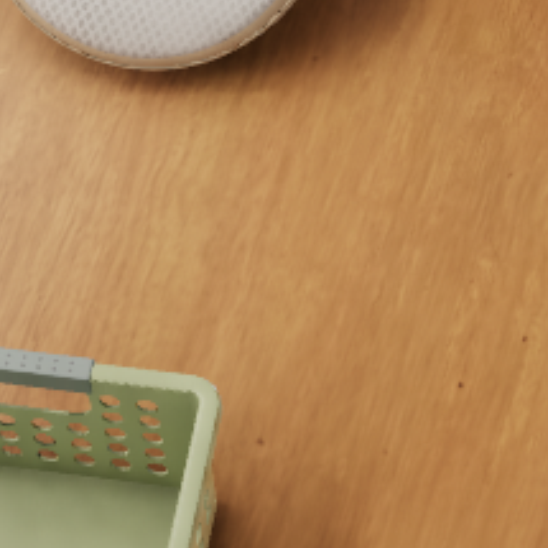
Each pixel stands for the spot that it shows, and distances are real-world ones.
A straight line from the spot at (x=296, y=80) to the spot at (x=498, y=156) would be 0.10 m long.
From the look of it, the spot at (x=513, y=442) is 1.55 m from the camera.
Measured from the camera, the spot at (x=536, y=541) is 1.52 m away.
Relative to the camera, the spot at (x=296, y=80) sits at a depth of 1.66 m.
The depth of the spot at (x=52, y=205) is 1.63 m.
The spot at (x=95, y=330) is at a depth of 1.59 m.
